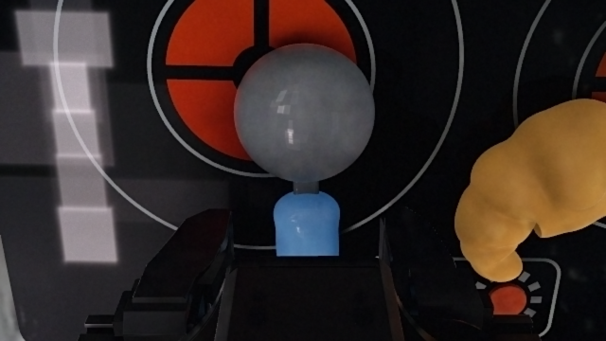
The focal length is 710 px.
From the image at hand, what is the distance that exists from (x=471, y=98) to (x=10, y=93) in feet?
0.40

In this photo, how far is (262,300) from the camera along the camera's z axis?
113 mm

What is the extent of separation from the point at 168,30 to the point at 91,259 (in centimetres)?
7.3

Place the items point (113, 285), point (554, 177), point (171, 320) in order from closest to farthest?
point (171, 320), point (554, 177), point (113, 285)

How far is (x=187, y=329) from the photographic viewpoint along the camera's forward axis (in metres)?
0.15

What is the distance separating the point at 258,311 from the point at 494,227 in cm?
9.4

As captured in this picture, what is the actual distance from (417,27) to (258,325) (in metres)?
0.10

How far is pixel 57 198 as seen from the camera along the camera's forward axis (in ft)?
0.66

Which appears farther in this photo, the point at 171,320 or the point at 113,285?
the point at 113,285

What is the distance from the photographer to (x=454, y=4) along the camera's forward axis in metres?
0.18

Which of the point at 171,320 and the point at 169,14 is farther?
the point at 169,14

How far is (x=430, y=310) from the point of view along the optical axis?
5.66 inches

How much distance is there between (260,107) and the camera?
16.9 cm

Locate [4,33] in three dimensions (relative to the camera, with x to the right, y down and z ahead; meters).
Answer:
(-0.076, -0.035, 0.180)

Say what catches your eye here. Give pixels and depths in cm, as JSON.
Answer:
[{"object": "orange yellow croissant", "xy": [527, 165], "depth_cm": 17.7}]

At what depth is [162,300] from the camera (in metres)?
0.15

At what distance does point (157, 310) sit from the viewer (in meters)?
0.15

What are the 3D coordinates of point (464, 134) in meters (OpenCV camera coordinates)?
(0.044, -0.010, 0.192)
